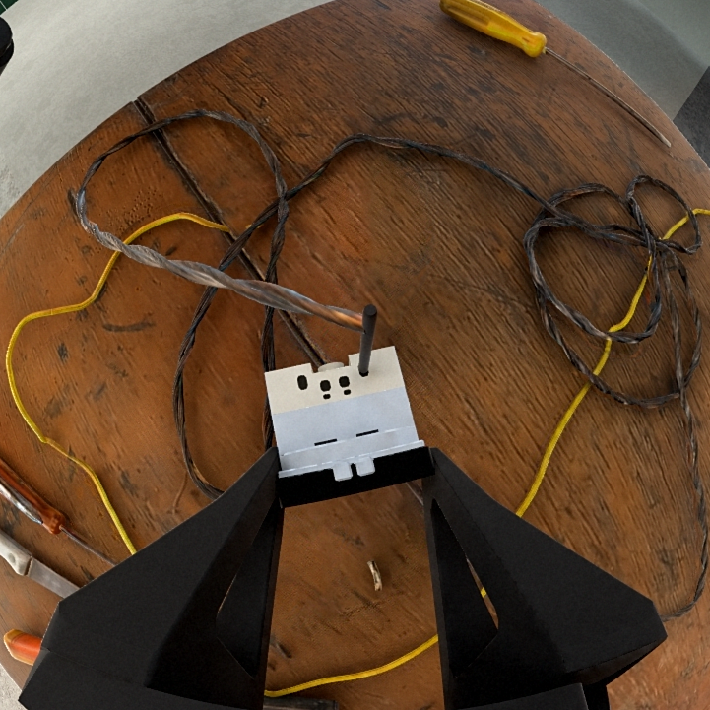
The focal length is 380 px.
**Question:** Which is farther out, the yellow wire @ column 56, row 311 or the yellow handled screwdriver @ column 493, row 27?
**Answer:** The yellow handled screwdriver.

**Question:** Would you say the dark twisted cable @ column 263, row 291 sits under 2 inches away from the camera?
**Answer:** No.

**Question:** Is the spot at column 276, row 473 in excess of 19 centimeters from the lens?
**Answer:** No.

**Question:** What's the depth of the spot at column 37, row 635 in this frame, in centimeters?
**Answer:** 13.8 centimeters.

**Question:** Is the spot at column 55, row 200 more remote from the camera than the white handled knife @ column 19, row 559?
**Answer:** Yes.

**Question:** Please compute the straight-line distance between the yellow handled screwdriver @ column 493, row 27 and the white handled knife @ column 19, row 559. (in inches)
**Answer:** 18.0 inches.

